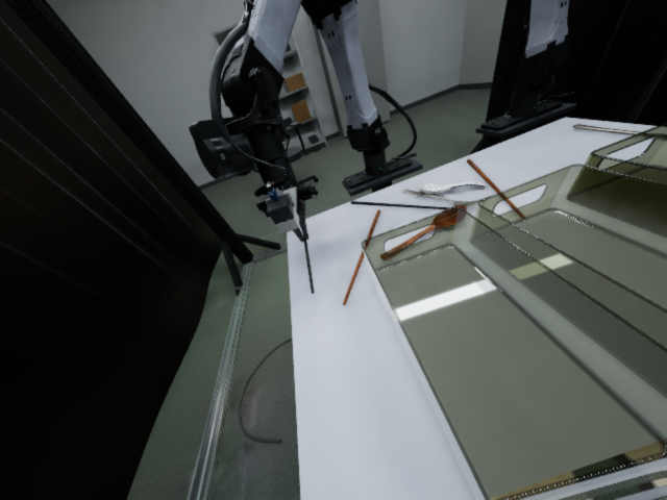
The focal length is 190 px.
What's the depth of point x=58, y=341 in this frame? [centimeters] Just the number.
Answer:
69.4
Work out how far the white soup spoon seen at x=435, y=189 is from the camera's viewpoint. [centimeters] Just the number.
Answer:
45.2
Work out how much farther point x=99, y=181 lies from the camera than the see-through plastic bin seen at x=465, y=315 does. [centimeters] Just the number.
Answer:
82.8
